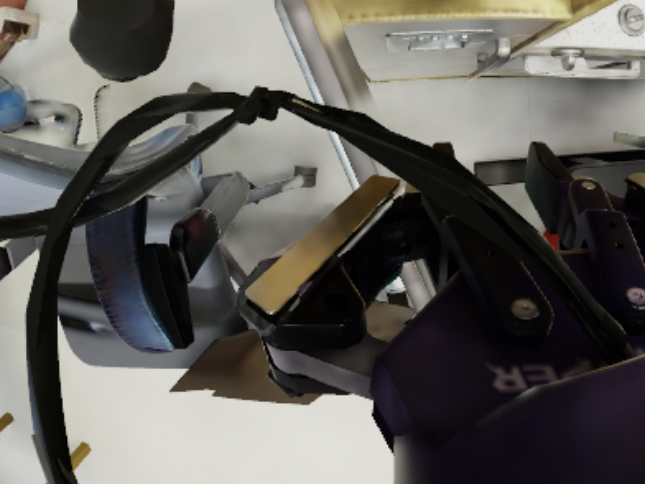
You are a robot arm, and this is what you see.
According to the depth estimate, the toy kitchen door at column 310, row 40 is 15.3 centimetres from the camera.
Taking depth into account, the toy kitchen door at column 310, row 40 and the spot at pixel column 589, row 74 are 67.9 centimetres apart.
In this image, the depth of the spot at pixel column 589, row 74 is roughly 58.9 centimetres.
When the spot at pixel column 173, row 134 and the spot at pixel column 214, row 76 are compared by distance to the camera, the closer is the spot at pixel column 173, row 134.
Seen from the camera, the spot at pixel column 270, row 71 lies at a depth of 111.6 centimetres.
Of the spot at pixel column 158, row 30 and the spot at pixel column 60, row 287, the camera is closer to the spot at pixel column 158, row 30.
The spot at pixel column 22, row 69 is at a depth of 128.1 centimetres.
